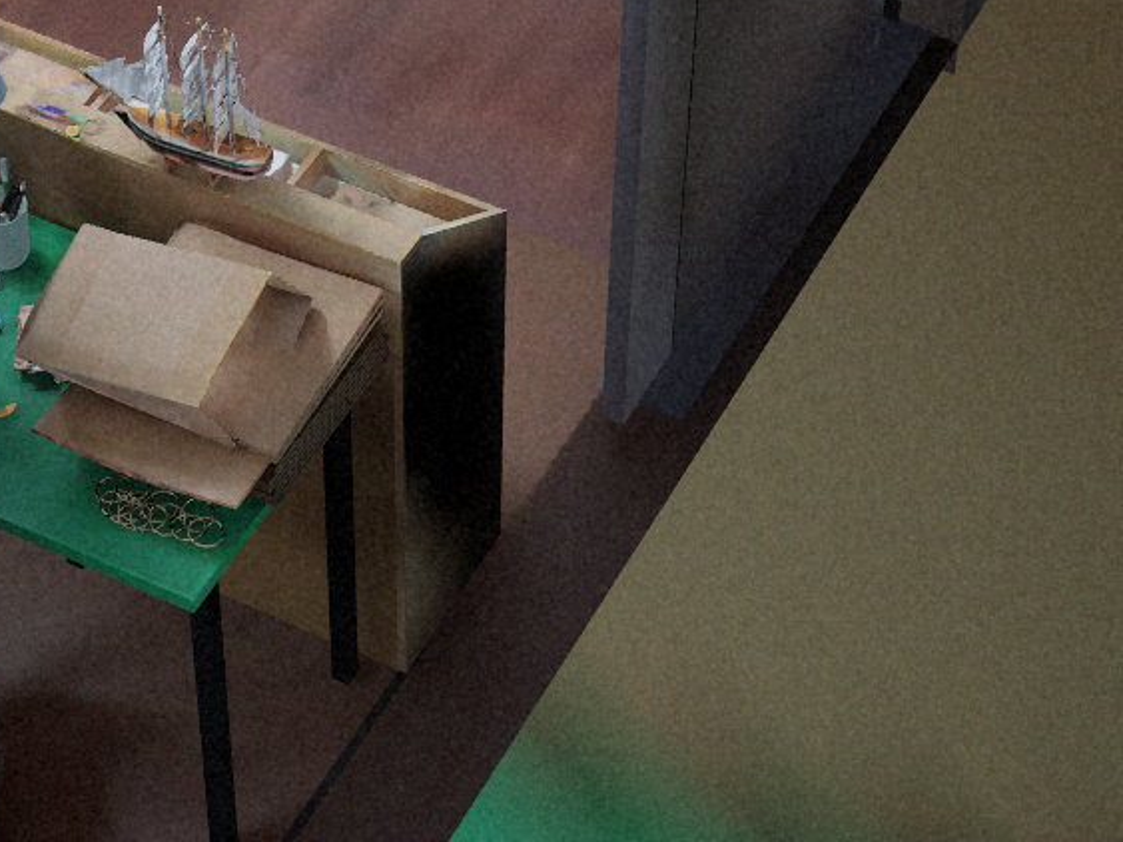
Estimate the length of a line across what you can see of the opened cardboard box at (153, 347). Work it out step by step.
Physical span ≈ 22.0 cm
Edges: (129, 406), (193, 251)
Span in the image = sqrt((193 - 129)^2 + (406 - 251)^2) = 168 px
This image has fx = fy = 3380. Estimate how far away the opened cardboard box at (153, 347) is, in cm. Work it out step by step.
Distance from the camera = focal length * physical span / span in the image = 3380 * 22.0 / 168 = 442.6 cm
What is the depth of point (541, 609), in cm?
526.3
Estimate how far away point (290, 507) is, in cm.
503.1
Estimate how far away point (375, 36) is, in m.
6.140
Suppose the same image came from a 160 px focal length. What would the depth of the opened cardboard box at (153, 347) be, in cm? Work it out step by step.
Distance from the camera = focal length * physical span / span in the image = 160 * 22.0 / 168 = 21.0 cm
